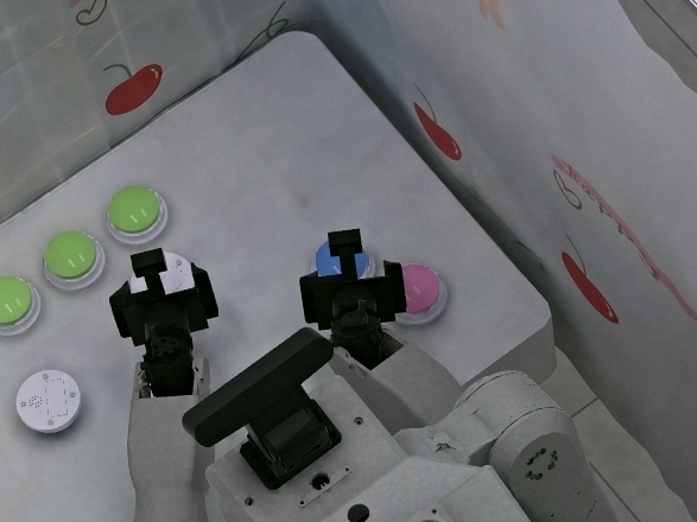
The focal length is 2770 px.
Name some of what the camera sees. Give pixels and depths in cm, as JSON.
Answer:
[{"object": "round button", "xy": [58, 407], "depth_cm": 372.2}, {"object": "green button", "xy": [8, 306], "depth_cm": 379.6}]

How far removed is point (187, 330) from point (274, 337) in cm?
21.8

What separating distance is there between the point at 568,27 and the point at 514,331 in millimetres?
803

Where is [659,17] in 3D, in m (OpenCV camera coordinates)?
(0.535, -0.420, 4.772)

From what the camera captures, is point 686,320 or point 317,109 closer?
point 686,320

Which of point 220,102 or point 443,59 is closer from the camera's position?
point 443,59

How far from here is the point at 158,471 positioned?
3465mm

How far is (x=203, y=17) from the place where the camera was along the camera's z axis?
382.4cm

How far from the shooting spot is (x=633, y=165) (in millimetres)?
3107

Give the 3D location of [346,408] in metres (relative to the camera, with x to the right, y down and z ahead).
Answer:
(-0.003, 0.160, 2.997)

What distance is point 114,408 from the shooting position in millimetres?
3759

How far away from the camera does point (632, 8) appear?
4785mm

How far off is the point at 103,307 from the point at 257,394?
0.961 meters

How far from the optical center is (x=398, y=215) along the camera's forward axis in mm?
3836

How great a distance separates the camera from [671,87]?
110.79 inches

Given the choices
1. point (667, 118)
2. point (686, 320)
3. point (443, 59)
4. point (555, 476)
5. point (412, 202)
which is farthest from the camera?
point (412, 202)

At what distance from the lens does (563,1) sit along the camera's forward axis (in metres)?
2.977

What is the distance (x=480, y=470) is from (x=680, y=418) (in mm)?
810
